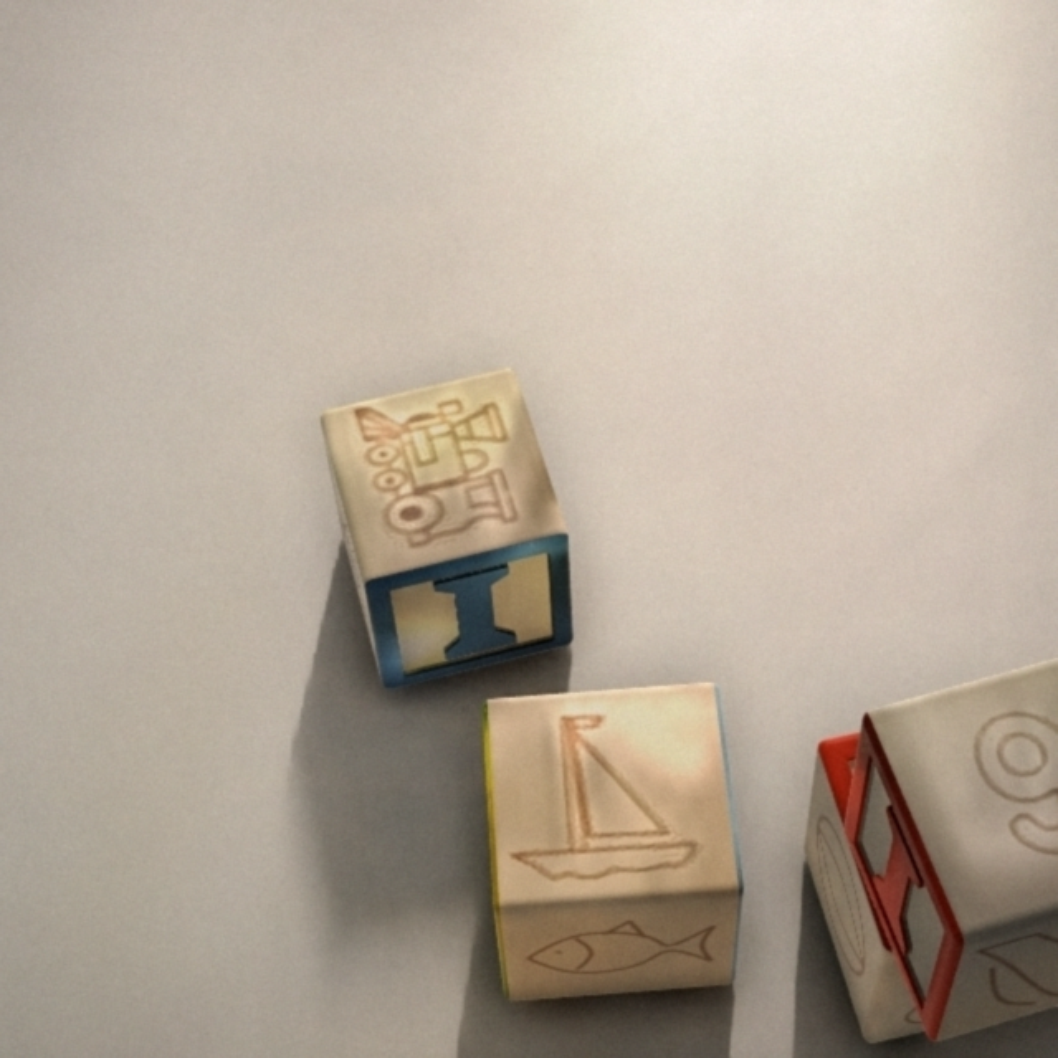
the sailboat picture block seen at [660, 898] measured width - 0.030 m.
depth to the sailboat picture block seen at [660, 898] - 0.280 m.
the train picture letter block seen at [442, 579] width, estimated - 0.030 m.
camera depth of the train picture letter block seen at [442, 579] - 0.311 m.
